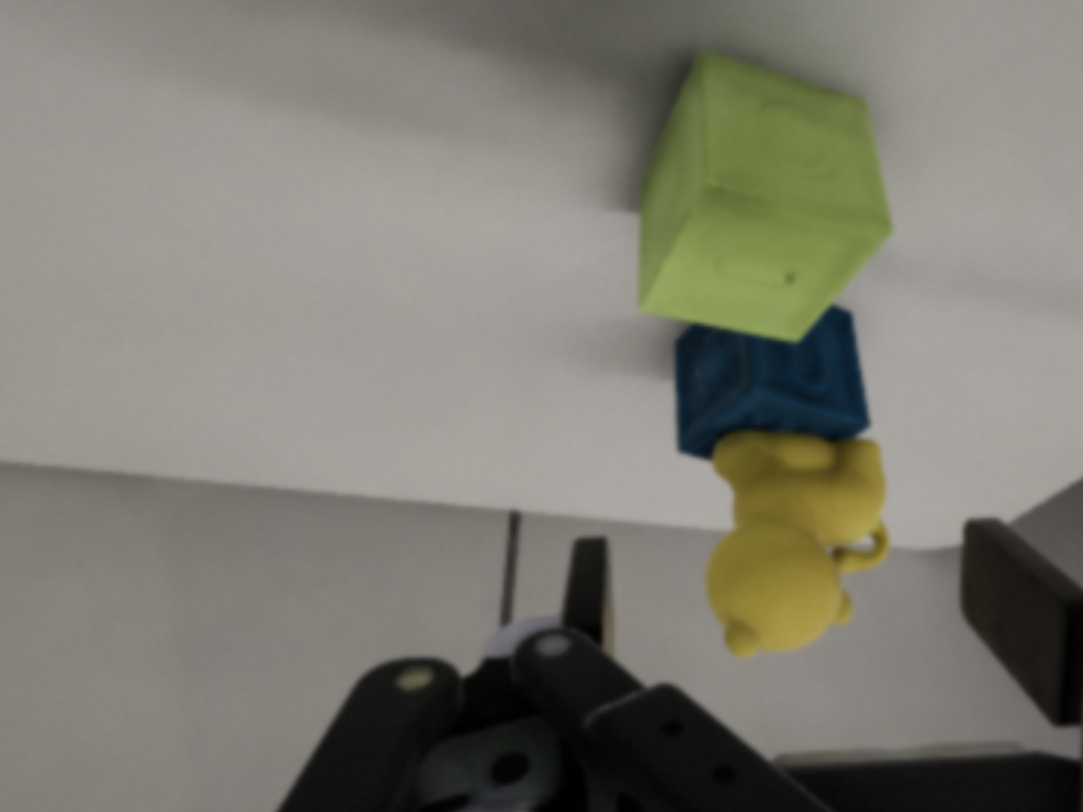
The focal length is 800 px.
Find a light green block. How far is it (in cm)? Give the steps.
Location: (758, 260)
Edges: (730, 328), (804, 81)
Apparent size = √((804 − 730)² + (328 − 81)²) = 258 px
Physical size ≈ 7.4 cm
Depth = focal length × physical size / apparent size = 800 × 7.4 / 258 = 22.9 cm
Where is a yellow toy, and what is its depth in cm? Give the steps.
Location: (807, 475)
Edges: (796, 434), (796, 649)
Apparent size = 649 − 434 = 215 px
Physical size ≈ 7.7 cm
Depth = focal length × physical size / apparent size = 800 × 7.7 / 215 = 28.7 cm
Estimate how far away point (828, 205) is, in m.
0.206
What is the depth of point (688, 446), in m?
0.310
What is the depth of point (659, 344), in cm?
34.7
